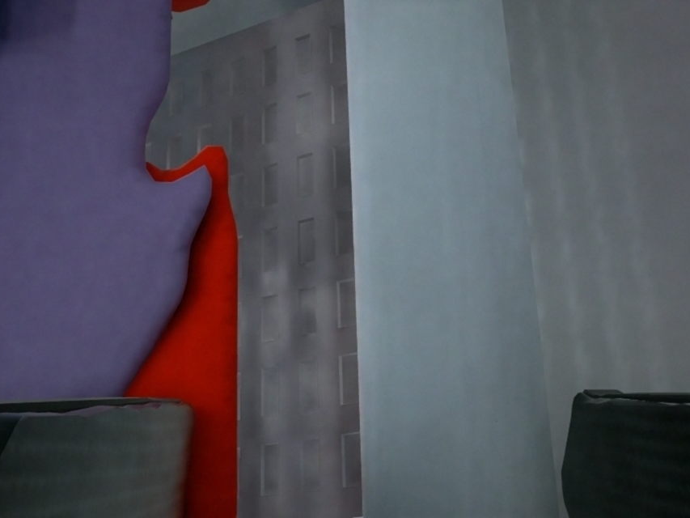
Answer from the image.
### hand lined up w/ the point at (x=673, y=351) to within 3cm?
No

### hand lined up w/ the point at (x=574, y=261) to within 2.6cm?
No

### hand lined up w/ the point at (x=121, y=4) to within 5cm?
Yes

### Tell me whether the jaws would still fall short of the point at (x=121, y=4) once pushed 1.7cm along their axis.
Yes

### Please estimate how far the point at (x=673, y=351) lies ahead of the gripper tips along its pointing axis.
About 5.1cm

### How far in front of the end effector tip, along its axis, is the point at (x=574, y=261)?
About 7.1cm

